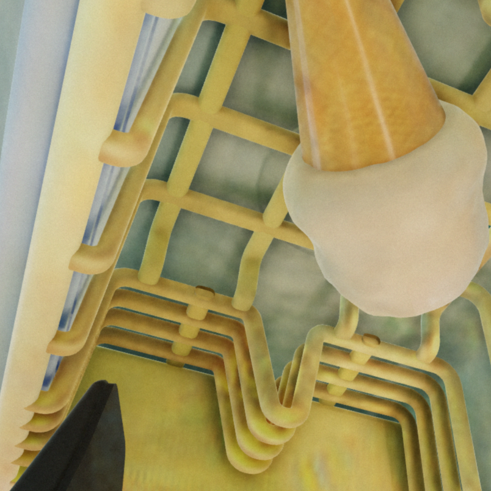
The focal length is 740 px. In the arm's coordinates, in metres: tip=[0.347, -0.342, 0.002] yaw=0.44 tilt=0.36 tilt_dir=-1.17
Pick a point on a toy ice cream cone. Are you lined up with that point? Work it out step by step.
Toy ice cream cone: pixel (412, 235)
Where the gripper would land: (323, 157)
Gap right in the image ≈ 0.017 m
Gap up in the image ≈ -0.009 m
Image right, in the arm's axes = (cos(yaw), sin(yaw)) = (cos(0.44), sin(0.44)) = (0.905, 0.426)
Image up, in the arm's axes = (-sin(yaw), cos(yaw)) = (-0.426, 0.905)
Move = gap right × image right + gap up × image up = 0.017 × (0.905, 0.426) + (-0.009) × (-0.426, 0.905) = (0.019, -0.001) m
Goal = tip + move = (0.347, -0.342) + (0.019, -0.001) = (0.366, -0.343) m
Distance to move = √(0.019² + (-0.001)²) = 0.019 m
Lined up (within 0.02 m)? 0.019 < 0.02, so yes
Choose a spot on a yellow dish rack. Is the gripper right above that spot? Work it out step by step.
Yellow dish rack: pixel (200, 433)
Where the gripper would land: (323, 157)
Gap right in the image ≈ -0.033 m
Gap up in the image ≈ -0.092 m
Image right, in the arm's axes = (cos(yaw), sin(yaw)) = (cos(0.44), sin(0.44)) = (0.905, 0.426)
Image up, in the arm's axes = (-sin(yaw), cos(yaw)) = (-0.426, 0.905)
Move = gap right × image right + gap up × image up = -0.033 × (0.905, 0.426) + (-0.092) × (-0.426, 0.905) = (0.009, -0.097) m
Goal = tip + move = (0.347, -0.342) + (0.009, -0.097) = (0.356, -0.439) m
Distance to move = √(0.009² + (-0.097)²) = 0.097 m
Lined up (within 0.02 m)? 0.097 ≥ 0.02, so no
